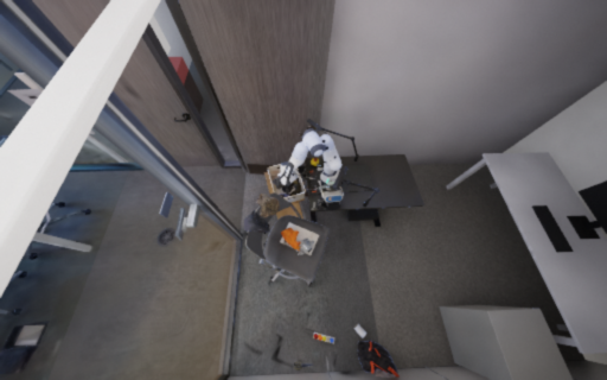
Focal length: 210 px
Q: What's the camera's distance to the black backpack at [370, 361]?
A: Roughly 1.95 meters.
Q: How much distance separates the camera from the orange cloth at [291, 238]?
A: Roughly 1.81 meters.
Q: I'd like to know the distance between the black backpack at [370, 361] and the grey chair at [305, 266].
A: Roughly 1.14 meters.
